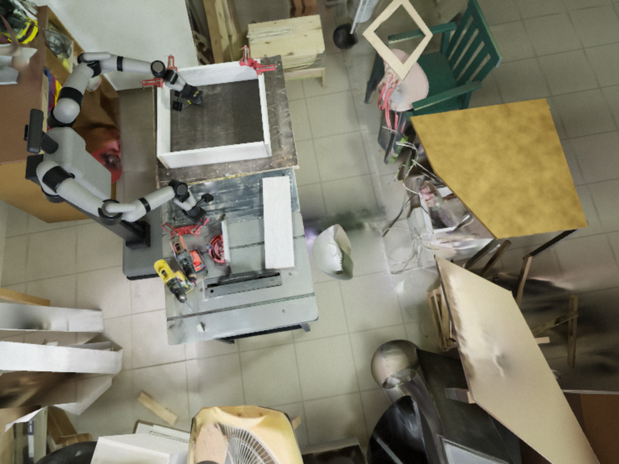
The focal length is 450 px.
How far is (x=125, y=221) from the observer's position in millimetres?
2529

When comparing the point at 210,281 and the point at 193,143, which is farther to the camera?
the point at 193,143

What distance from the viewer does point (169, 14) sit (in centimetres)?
299.0

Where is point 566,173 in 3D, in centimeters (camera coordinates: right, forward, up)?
(127.3, 221.8, 29.0)

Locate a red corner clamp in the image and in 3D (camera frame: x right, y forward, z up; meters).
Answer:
(245, 61), at (-0.322, 2.244, 0.856)

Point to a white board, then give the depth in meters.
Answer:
(280, 254), 2.051 meters

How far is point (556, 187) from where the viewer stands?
2.200 m

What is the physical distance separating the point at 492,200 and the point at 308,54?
5.528ft

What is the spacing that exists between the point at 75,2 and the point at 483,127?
2.637 metres

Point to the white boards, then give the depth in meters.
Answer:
(53, 357), 2.365 meters

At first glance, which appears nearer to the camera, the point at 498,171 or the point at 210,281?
the point at 210,281

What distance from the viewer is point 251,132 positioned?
227.9cm

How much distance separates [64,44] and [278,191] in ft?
5.838

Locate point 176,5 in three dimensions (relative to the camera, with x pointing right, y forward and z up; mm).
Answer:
(-876, 2938, 1490)

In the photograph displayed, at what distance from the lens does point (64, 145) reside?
1782 mm

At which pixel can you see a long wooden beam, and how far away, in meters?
(221, 34), 3.236 meters

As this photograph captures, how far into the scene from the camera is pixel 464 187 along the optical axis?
7.319 feet

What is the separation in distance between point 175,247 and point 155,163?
60.1cm

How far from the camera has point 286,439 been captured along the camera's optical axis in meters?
2.061

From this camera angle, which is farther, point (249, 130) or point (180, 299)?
point (249, 130)

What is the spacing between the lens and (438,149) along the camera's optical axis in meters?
2.303
